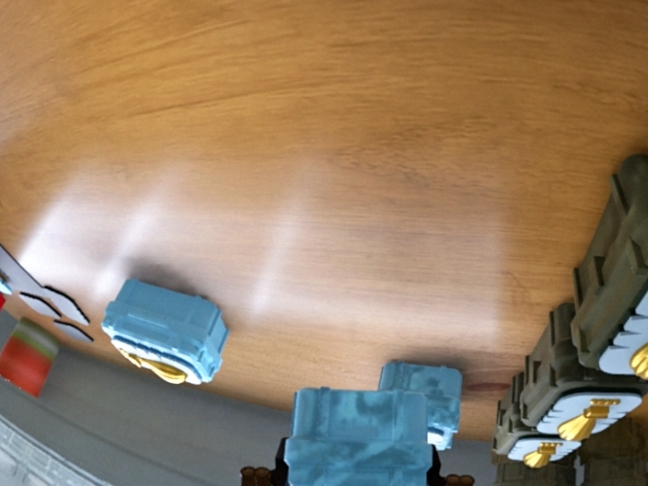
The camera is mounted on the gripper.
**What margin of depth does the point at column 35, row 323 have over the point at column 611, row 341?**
About 472 mm.

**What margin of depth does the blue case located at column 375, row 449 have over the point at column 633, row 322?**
About 46 mm.

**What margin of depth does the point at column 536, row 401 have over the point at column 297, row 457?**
About 49 mm.

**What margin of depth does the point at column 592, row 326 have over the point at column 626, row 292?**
About 30 mm.

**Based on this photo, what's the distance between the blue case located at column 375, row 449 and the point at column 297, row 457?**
Estimated: 35 mm.

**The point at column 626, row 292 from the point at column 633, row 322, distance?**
Roughly 12 mm in a straight line.

